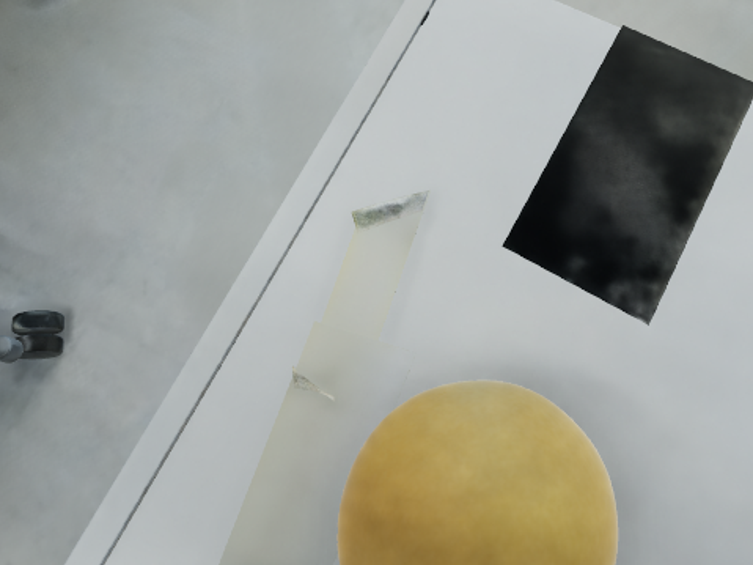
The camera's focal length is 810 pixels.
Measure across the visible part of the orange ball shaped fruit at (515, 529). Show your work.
True size: about 6.0 cm
Edge pixels: (338, 529), (617, 529)
Size in the image = 617 - 338 = 279 px
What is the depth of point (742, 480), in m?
0.221
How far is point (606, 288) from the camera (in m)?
0.239
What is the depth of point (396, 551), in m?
0.162
